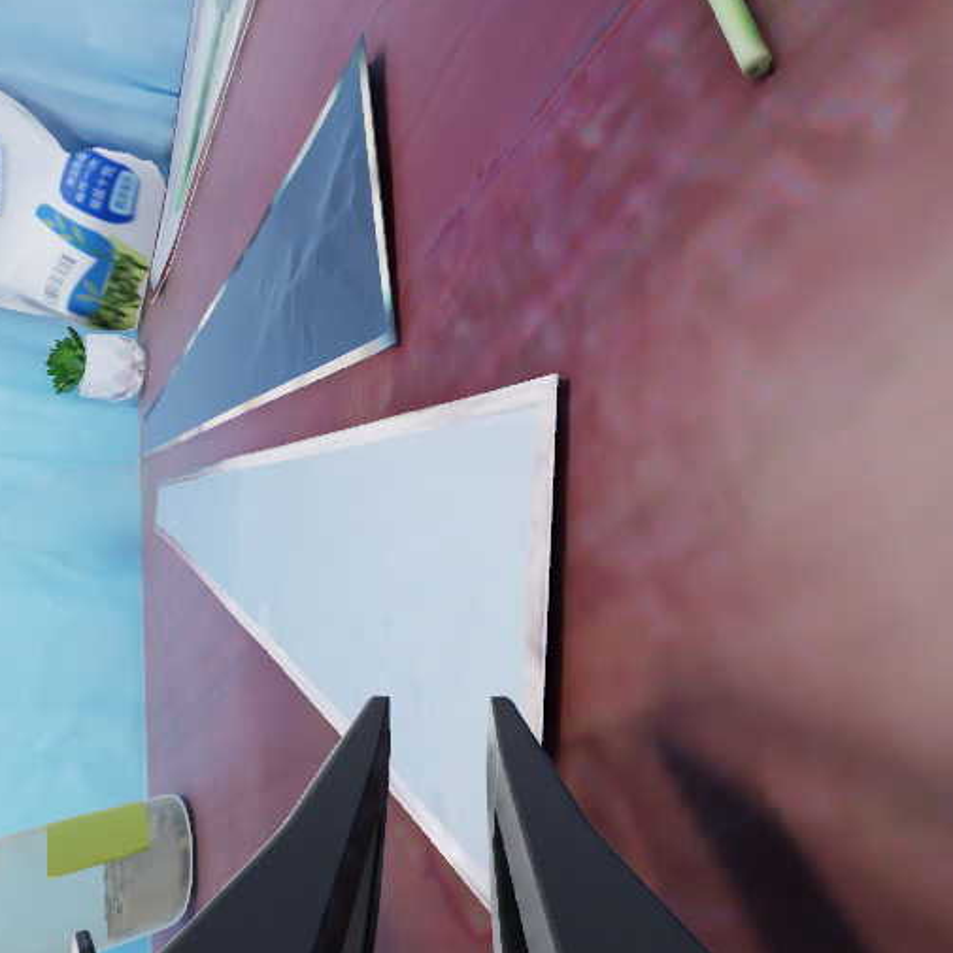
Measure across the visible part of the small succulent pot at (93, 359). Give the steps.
Actual size ≈ 5.7 cm
Edge pixels: (90, 397), (99, 334)
Size in pixels = √((99 − 90)² + (397 − 334)²) = 64 px
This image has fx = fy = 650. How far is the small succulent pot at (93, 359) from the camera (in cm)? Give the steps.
Distance from the camera = focal length × actual size ÷ size in pixels = 650 × 5.7 ÷ 64 = 57.9 cm
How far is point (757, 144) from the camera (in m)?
0.111
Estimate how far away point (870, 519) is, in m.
0.092
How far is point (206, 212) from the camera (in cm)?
44.3
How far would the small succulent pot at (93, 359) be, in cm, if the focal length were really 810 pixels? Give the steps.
Distance from the camera = focal length × actual size ÷ size in pixels = 810 × 5.7 ÷ 64 = 72.1 cm
